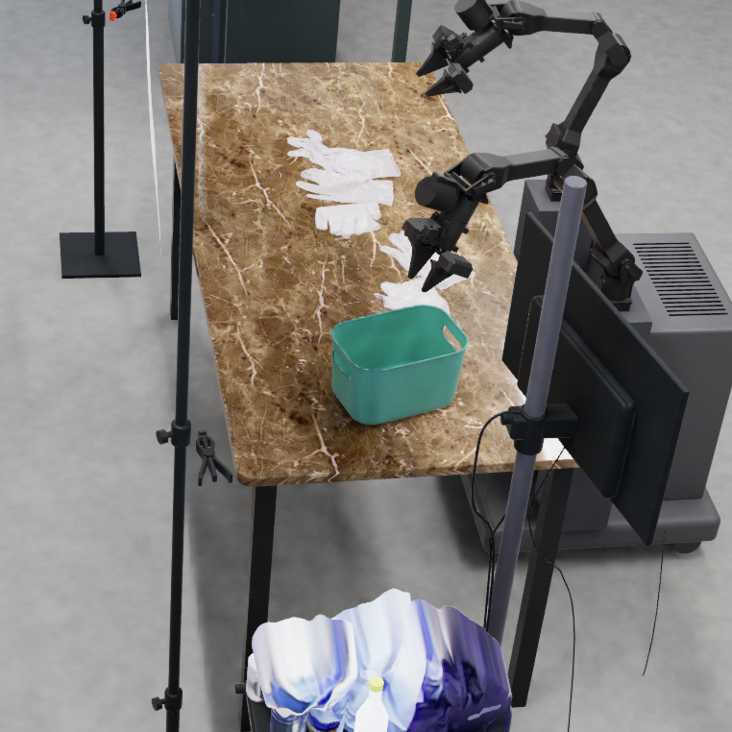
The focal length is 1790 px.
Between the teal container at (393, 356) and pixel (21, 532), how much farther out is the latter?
63cm

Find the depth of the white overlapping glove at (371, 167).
418cm

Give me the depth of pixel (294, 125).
433cm

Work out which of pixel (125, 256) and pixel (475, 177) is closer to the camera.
pixel (475, 177)

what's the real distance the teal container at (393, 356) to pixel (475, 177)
41cm

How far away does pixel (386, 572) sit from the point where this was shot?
418cm

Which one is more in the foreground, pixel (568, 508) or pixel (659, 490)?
pixel (659, 490)

